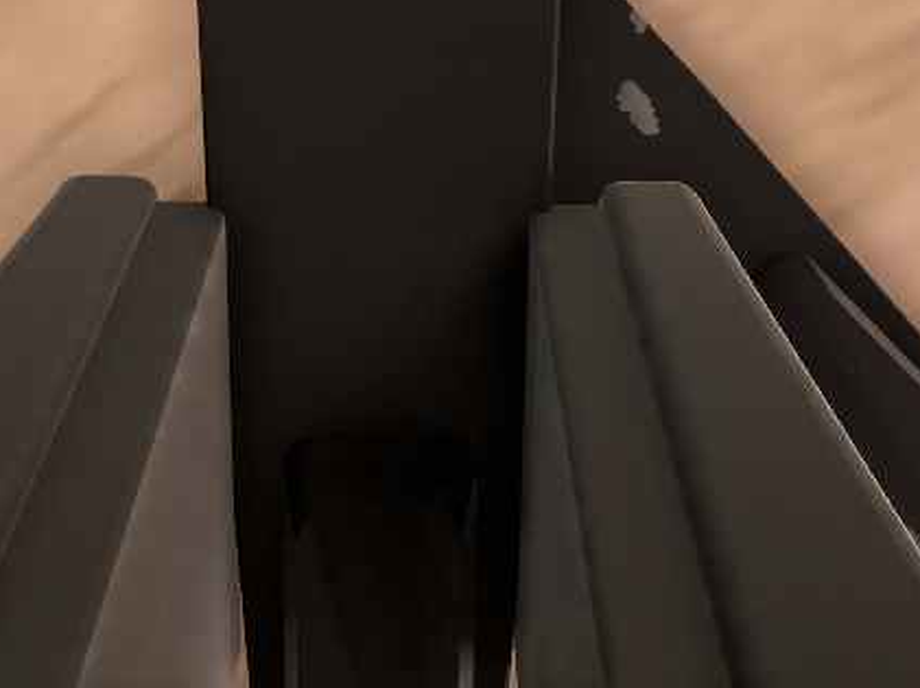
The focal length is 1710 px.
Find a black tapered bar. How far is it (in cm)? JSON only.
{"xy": [352, 66], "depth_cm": 6.9}
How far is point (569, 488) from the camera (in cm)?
5.1
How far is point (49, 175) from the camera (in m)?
0.10
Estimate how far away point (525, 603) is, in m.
0.07
